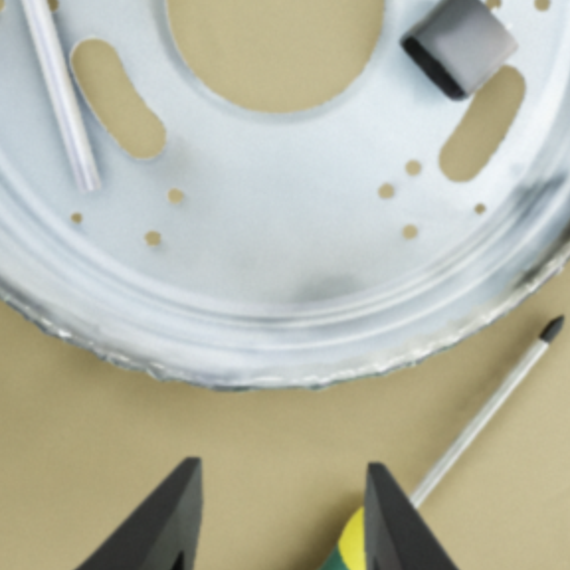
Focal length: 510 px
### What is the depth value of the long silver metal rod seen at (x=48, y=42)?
approximately 158 mm

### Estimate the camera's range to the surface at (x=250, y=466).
approximately 207 mm

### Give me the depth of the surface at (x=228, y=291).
approximately 187 mm

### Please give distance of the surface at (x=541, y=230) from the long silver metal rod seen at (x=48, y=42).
approximately 169 mm

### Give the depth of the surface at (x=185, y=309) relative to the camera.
approximately 186 mm

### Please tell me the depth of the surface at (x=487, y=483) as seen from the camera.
approximately 206 mm

